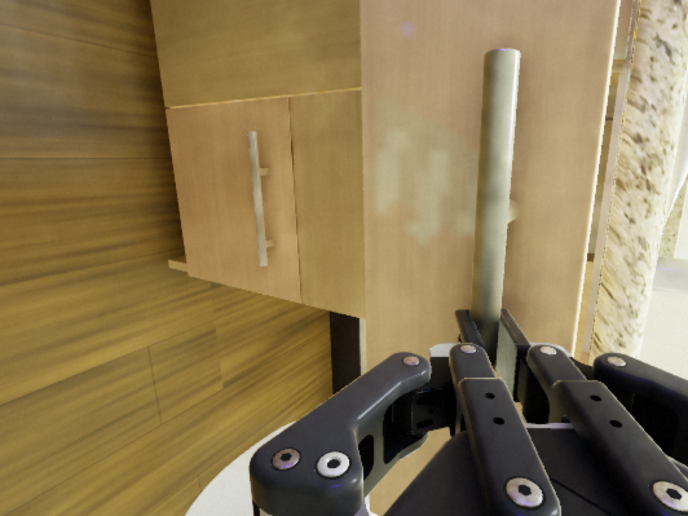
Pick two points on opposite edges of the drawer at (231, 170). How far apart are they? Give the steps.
Actual size ~ 30.6 cm
Edge pixels: (227, 103), (239, 288)
Size in the image = sqrt((239 - 227)**2 + (288 - 103)**2) = 185 px
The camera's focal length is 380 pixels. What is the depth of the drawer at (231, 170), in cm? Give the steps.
Distance from the camera = focal length * actual size / size in the image = 380 * 30.6 / 185 = 62.9 cm
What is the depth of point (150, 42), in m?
0.731
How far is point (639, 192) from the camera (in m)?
0.338
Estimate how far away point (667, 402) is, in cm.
10.1
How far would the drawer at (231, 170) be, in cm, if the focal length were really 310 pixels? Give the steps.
Distance from the camera = focal length * actual size / size in the image = 310 * 30.6 / 185 = 51.3 cm
